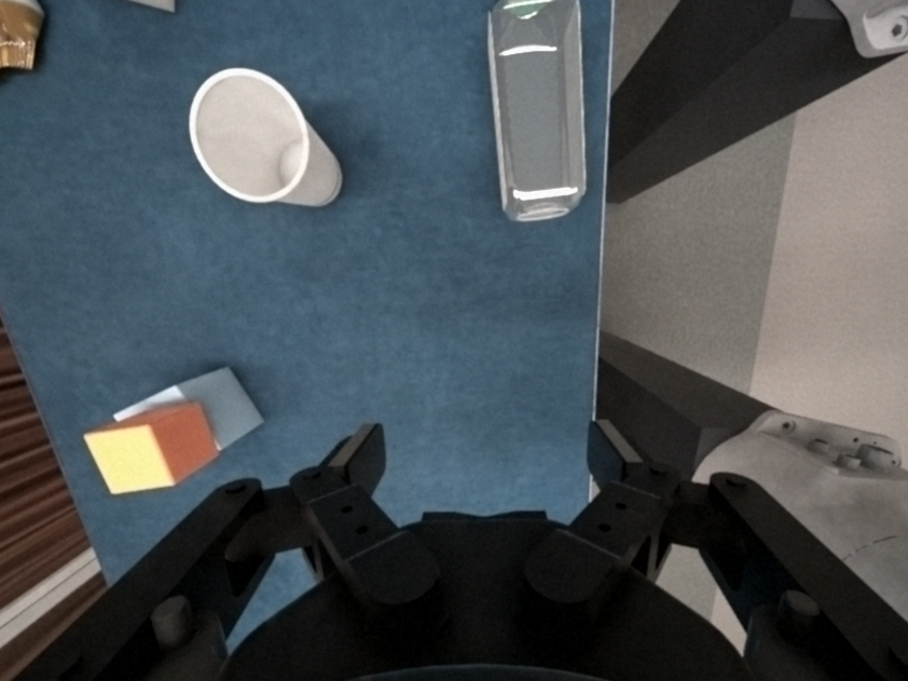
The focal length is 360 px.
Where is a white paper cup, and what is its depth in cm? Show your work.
Pixel: (235, 141)
Opposite edges: (213, 180), (302, 116)
Apparent span = sqrt((302 - 213)^2 + (180 - 116)^2) = 110 px
Real span ≈ 7.3 cm
Distance = focal length * real span / apparent span = 360 * 7.3 / 110 = 23.9 cm
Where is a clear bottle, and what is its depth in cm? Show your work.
Pixel: (539, 132)
Opposite edges: (489, 63), (581, 60)
Apparent span = sqrt((581 - 489)^2 + (63 - 60)^2) = 92 px
Real span ≈ 6.7 cm
Distance = focal length * real span / apparent span = 360 * 6.7 / 92 = 26.2 cm
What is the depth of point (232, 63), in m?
0.292
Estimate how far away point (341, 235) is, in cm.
32.8
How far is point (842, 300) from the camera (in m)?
1.087
